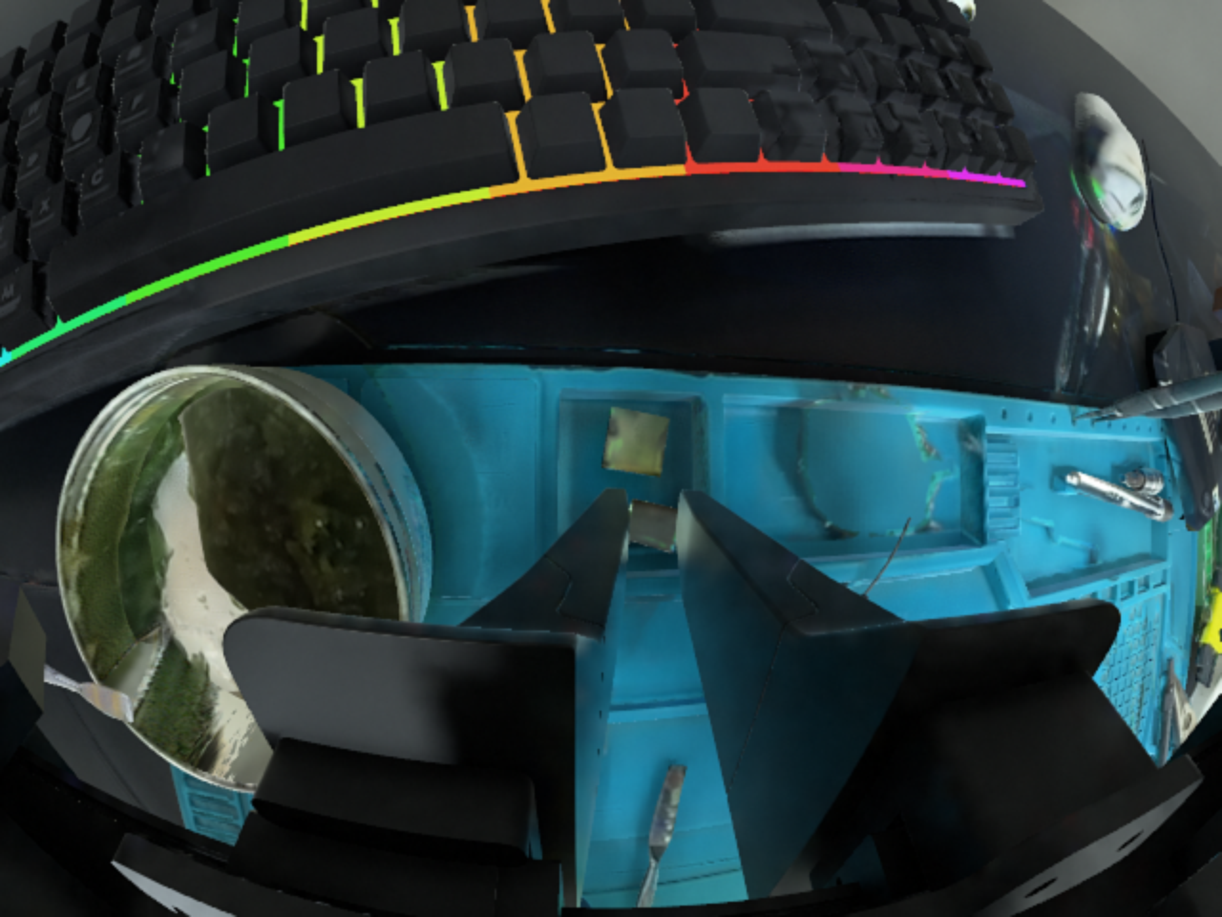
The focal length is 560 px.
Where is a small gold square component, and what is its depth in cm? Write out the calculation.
Location: (648, 440)
Opposite edges: (630, 473), (640, 412)
Size in the image = √((640 − 630)² + (473 − 412)²) = 62 px
Physical size ≈ 1.5 cm
Distance from the camera = focal length × physical size ÷ size in the image = 560 × 1.5 ÷ 62 = 13.5 cm
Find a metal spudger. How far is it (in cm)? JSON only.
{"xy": [673, 791], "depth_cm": 12.4}
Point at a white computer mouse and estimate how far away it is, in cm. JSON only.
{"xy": [1112, 188], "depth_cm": 16.9}
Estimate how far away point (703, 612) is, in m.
0.088
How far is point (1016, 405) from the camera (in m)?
0.147
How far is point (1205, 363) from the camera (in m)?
0.167
